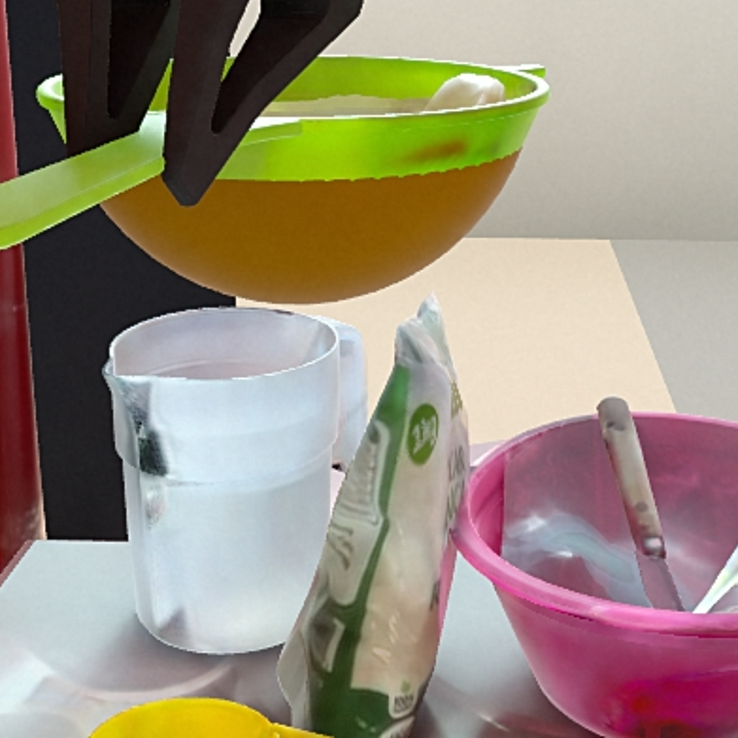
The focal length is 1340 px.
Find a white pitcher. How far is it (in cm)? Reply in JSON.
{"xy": [201, 442], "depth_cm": 68.4}
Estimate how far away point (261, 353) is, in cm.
80.0
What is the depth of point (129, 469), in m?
0.718
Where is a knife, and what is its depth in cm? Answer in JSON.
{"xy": [654, 567], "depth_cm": 70.5}
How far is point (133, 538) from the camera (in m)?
0.729
